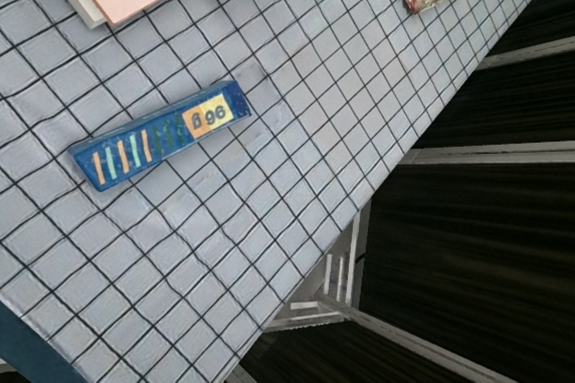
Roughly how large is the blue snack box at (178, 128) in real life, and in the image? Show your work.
True size: about 20.6 cm
Edge pixels: (80, 172), (245, 99)
Size in pixels = sqrt((245 - 80)^2 + (172 - 99)^2) = 180 px
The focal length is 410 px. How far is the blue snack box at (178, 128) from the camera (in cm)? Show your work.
Distance from the camera = focal length * true size / size in pixels = 410 * 20.6 / 180 = 46.9 cm
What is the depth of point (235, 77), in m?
0.56
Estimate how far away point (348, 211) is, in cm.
66.1
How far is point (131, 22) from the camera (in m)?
0.49
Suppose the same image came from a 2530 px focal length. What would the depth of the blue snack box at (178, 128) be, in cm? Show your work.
Distance from the camera = focal length * true size / size in pixels = 2530 * 20.6 / 180 = 289.5 cm
